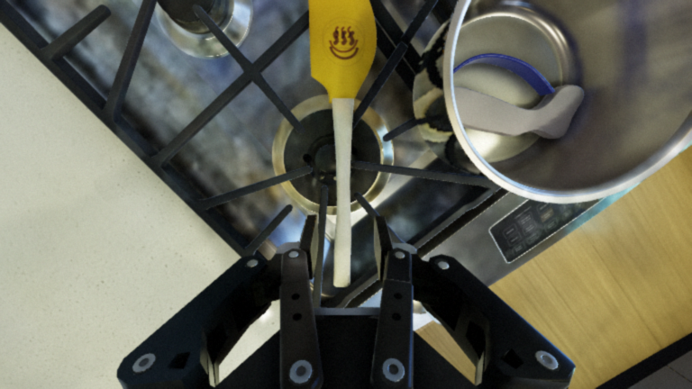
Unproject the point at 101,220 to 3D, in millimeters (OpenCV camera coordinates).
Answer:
(-303, 32, 315)

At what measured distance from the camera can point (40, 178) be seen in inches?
11.93

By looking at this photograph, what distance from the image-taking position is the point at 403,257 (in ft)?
0.393

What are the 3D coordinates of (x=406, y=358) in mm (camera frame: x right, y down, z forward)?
(18, 48, 73)

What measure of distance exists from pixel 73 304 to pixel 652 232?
215.4 centimetres

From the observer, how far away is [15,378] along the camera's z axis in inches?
14.13

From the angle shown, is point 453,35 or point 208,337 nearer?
point 208,337

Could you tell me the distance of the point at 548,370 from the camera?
0.074 meters

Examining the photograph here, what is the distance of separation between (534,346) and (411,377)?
1.72 inches

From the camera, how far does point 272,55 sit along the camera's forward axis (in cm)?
23.9

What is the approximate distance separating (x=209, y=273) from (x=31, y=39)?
287 millimetres

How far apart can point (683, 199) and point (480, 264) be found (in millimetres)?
1765

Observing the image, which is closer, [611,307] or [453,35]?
[453,35]

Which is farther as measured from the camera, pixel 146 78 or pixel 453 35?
pixel 146 78

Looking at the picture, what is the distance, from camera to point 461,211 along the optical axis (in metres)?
0.275

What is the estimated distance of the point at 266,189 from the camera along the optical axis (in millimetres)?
327

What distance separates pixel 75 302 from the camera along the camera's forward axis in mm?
336
